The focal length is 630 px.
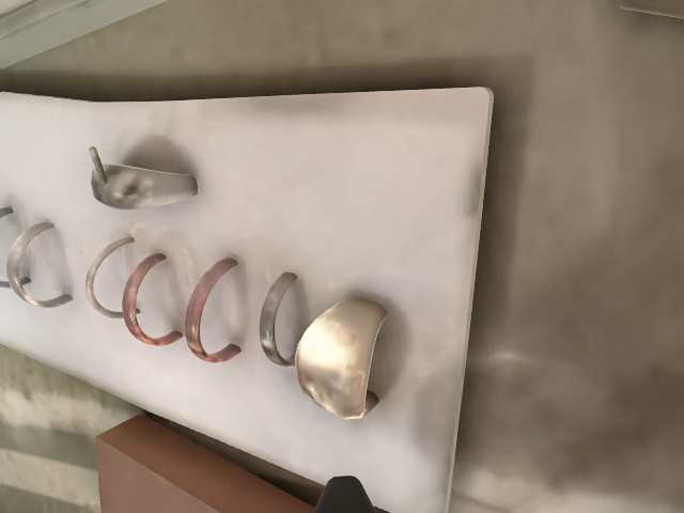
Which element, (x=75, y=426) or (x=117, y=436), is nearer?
(x=117, y=436)

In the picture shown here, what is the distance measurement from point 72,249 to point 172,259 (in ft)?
0.112

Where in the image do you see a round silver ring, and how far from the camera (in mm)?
(59, 300), 158 mm

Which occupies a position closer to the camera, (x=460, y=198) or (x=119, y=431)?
(x=460, y=198)

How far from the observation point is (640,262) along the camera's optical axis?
9.6 centimetres

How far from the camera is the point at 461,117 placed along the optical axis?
0.091 metres

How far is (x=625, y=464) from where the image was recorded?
10.7 cm

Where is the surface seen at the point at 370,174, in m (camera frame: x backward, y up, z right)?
(-0.102, 0.013, 0.005)

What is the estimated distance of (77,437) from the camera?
200 millimetres

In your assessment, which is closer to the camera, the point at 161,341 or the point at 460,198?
the point at 460,198

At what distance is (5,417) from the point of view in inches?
8.66

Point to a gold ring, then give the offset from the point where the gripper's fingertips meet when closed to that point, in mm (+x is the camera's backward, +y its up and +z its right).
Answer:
[335, 344], offset (1, 27, -1)

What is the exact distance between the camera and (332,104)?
10.1 centimetres

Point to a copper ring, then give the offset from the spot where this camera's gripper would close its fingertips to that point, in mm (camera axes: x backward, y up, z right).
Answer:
(137,274), offset (-27, 37, -43)

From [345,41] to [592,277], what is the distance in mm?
57

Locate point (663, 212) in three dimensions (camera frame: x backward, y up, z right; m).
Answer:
(-0.092, 0.007, 0.047)

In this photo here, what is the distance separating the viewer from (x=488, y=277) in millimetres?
110

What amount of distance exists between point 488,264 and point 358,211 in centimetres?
2.5

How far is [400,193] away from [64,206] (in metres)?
0.088

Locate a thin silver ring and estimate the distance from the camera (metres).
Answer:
(93, 268), 0.134 metres

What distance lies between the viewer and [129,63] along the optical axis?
13.5 cm
